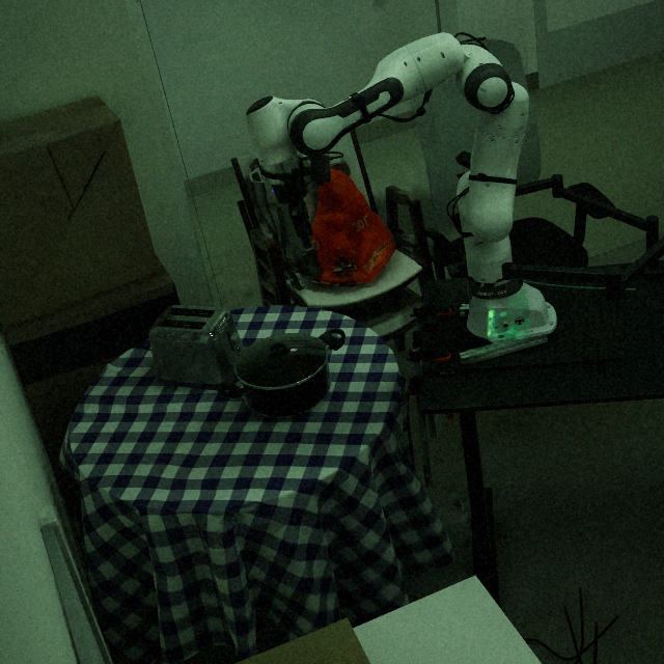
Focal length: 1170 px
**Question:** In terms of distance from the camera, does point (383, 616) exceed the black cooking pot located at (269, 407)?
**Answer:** nope

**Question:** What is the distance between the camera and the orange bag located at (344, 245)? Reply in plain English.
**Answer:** That's 4.00 metres.

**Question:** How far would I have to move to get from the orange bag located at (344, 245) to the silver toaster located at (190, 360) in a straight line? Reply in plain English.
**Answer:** Roughly 1.02 metres.

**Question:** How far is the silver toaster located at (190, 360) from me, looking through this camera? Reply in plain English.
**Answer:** Roughly 3.15 metres.

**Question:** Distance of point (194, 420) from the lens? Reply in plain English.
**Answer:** I'd estimate 3.10 metres.

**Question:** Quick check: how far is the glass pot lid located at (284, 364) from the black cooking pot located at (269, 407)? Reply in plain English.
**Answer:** Around 0.12 metres, point to point.

